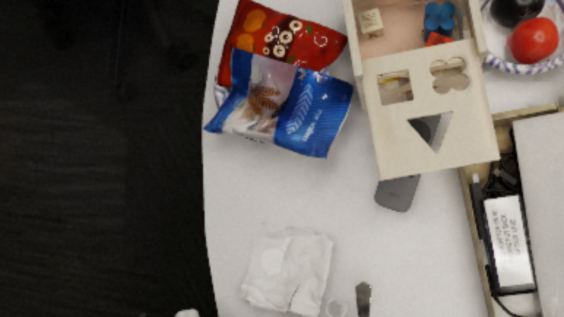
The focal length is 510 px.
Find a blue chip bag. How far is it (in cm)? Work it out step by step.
Position in the image: (309, 108)
Opposite edges: (269, 143), (292, 64)
Span in pixels = √((292 - 269)² + (143 - 64)²) = 82 px
True span ≈ 10.2 cm
Distance = focal length · true span / span in pixels = 510 · 10.2 / 82 = 63.4 cm
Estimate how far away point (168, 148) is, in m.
1.538
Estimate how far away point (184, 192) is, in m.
1.514
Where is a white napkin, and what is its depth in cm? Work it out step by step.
Position in the image: (294, 282)
Opposite edges: (278, 310), (296, 228)
Span in pixels = √((296 - 278)² + (310 - 228)²) = 84 px
True span ≈ 10.7 cm
Distance = focal length · true span / span in pixels = 510 · 10.7 / 84 = 65.0 cm
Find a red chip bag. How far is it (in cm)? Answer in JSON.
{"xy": [311, 48], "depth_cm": 63.4}
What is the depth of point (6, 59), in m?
1.648
